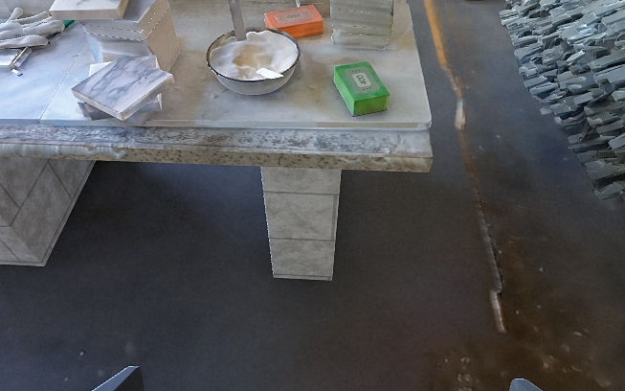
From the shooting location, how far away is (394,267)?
1477 mm

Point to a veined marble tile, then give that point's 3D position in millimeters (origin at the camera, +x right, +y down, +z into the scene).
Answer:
[135, 86], at (-248, -152, 630)

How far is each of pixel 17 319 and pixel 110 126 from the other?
1.00 m

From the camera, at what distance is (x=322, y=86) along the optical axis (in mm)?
749

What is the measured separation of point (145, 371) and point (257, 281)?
415mm

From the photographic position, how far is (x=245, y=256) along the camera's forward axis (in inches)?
59.07

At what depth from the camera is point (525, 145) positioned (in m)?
1.86

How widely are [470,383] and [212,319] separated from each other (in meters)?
0.76

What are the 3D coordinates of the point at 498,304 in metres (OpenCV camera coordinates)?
(0.571, 0.335, 1.397)

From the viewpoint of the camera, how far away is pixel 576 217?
5.317ft

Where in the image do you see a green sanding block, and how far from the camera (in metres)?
[363,99], 0.680 metres

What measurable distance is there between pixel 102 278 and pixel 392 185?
106.6cm

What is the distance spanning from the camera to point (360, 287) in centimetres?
142.8

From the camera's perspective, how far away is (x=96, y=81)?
0.64 metres

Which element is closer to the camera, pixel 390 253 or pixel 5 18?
pixel 5 18

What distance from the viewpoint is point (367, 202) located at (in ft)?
5.43

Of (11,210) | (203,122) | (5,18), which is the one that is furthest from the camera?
(11,210)

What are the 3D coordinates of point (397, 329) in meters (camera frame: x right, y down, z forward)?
(0.253, 0.398, 1.340)

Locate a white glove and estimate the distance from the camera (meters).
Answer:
(8, 32), 0.818 meters

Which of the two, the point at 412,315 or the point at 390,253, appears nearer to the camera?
the point at 412,315
